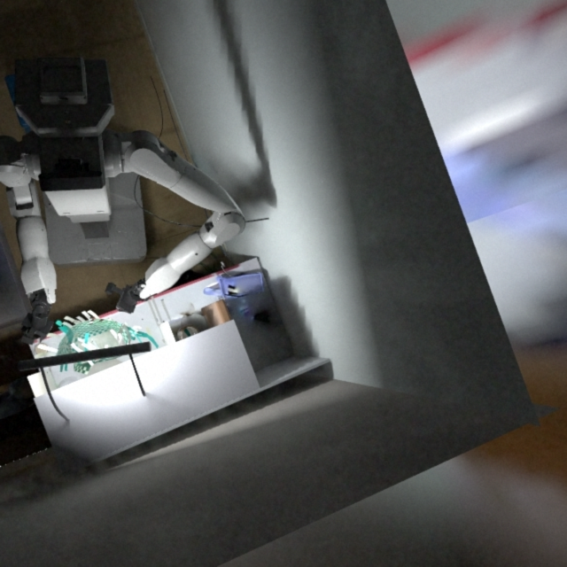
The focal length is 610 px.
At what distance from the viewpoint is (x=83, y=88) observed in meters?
1.75

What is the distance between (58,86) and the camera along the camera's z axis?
1775 mm

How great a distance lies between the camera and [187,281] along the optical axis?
347.2cm

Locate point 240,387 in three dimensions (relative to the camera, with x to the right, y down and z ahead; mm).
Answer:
(-162, 392, 2291)

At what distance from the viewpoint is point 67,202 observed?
6.660 feet

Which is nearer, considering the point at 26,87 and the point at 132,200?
the point at 26,87

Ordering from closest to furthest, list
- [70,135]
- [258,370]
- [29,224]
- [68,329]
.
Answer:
[70,135], [29,224], [68,329], [258,370]

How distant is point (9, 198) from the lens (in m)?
2.28

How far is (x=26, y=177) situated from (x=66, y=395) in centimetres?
77.1

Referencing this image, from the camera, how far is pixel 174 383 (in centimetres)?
223.4

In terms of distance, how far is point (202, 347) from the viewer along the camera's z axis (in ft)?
7.45

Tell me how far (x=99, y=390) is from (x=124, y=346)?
357 millimetres

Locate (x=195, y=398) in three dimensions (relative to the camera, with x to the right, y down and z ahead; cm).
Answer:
(-32.6, 42.4, 224.7)

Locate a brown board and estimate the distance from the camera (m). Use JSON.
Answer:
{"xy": [212, 314], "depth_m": 2.508}

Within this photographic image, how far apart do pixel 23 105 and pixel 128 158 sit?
34.8cm

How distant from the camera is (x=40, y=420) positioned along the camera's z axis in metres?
3.16

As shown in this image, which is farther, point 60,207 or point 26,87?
point 60,207

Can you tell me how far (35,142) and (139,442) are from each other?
108.2cm
